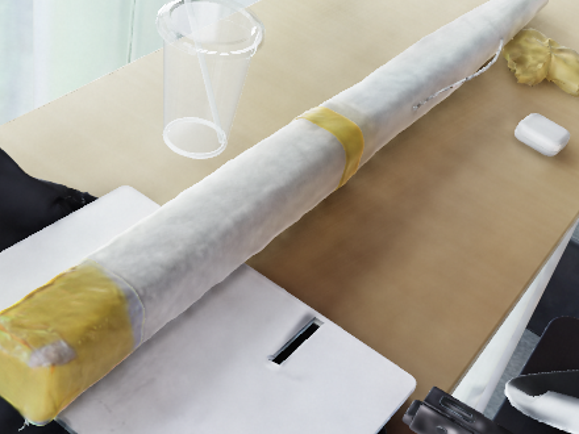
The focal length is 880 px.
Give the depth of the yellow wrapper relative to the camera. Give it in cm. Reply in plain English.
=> I'd say 106.7 cm.
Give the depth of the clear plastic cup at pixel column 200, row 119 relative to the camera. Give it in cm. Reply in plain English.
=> I'd say 78.5 cm.
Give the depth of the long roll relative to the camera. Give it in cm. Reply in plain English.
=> I'd say 53.3 cm.
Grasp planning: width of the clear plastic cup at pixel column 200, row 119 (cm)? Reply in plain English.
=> My estimate is 6.6 cm.
